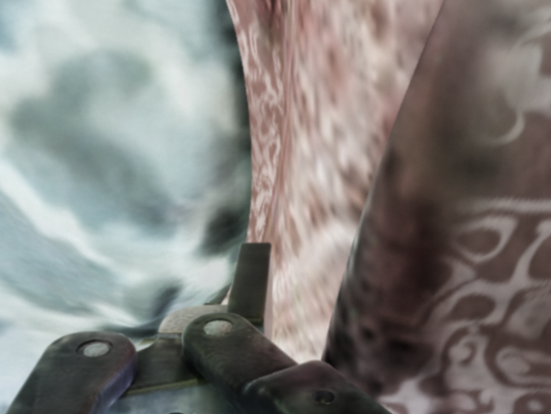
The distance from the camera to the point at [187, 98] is 266 millimetres.
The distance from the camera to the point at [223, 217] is 301 millimetres.
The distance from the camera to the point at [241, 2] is 239 millimetres.
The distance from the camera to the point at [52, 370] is 106 millimetres.
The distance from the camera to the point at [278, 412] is 91 millimetres.
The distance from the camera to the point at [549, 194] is 85 millimetres.
